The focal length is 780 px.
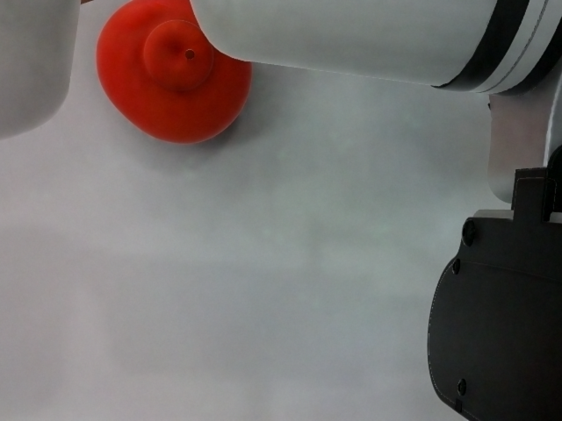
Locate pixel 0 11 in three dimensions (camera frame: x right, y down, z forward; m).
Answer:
(-0.044, -0.031, 0.124)

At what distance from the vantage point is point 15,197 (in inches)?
17.75

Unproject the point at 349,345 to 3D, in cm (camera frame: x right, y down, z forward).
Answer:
(4.2, 8.3, 47.9)

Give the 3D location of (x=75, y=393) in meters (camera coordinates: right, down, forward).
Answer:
(-0.120, 0.106, 0.456)

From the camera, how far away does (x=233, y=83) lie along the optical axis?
0.409m

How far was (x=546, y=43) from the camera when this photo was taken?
15.3cm

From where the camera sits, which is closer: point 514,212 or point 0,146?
point 514,212

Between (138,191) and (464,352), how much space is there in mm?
309

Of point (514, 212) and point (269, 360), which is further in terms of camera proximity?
point (269, 360)

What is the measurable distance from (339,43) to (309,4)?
11mm

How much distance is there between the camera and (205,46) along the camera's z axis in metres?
0.390

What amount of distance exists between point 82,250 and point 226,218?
0.086 meters

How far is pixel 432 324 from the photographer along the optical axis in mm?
205

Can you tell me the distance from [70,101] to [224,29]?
0.324 metres

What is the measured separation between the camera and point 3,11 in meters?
0.125

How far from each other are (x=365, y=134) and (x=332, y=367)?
0.475ft

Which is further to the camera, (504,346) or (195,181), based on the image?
(195,181)

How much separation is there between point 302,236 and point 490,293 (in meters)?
0.304

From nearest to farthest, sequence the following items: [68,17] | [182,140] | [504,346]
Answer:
[68,17] → [504,346] → [182,140]

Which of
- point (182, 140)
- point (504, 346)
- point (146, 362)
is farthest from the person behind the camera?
point (146, 362)

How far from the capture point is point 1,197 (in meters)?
0.450

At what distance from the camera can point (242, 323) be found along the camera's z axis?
0.470 m

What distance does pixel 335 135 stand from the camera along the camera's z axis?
478mm
